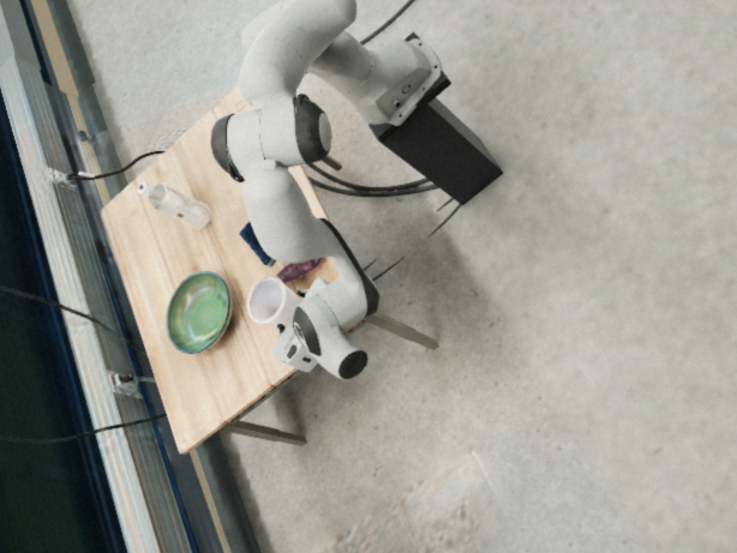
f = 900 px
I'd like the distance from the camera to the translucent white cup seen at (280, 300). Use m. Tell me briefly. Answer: Roughly 2.04m from the viewpoint.
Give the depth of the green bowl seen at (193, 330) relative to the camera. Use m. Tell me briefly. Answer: Roughly 2.19m.
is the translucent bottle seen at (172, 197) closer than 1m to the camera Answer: no
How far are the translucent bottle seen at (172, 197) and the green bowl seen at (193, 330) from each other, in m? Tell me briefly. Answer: The distance is about 0.33m.
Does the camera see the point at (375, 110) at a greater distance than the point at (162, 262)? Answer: no
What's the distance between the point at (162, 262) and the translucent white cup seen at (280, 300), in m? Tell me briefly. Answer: It's about 0.46m.
